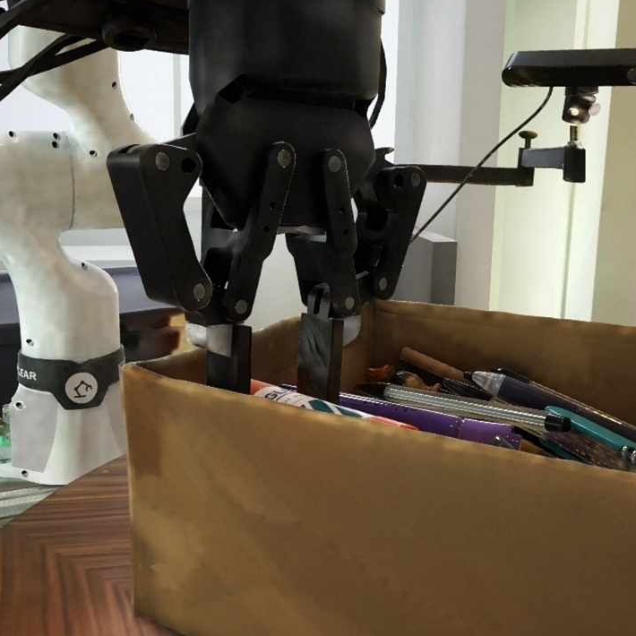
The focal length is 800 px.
<question>What's the distance to the clear pen at (389, 394) from the camera position, in centimeters? Roughly is fine. Write numbers in words.</question>
<answer>forty-four centimetres</answer>
<question>checking depth order, point (574, 633) or point (65, 530) nearer the camera?</question>
<answer>point (574, 633)</answer>
<question>Which object lies further away from the lens, point (133, 165) or point (51, 243)?</question>
<answer>point (51, 243)</answer>
<question>How far off is point (339, 611) from whoever took this picture, in centimeters? Roughly is fine. Write numbers in words.</question>
<answer>twenty-seven centimetres</answer>
